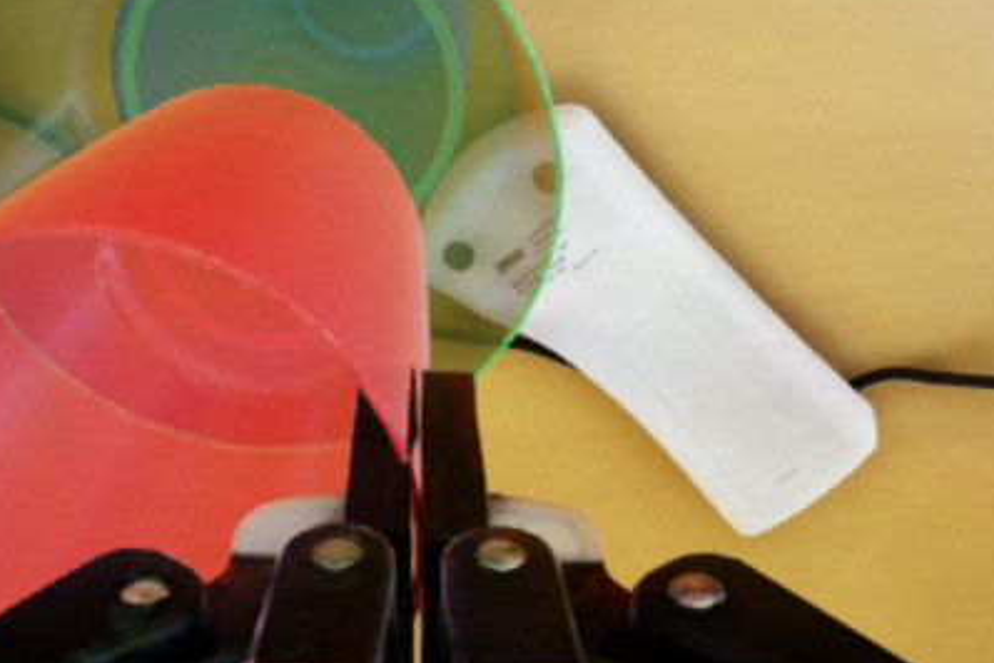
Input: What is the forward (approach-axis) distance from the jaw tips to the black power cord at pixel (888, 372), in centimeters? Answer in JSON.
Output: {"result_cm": 19.6}
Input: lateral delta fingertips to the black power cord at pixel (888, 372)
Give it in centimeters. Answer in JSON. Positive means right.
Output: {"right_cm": 12.9}
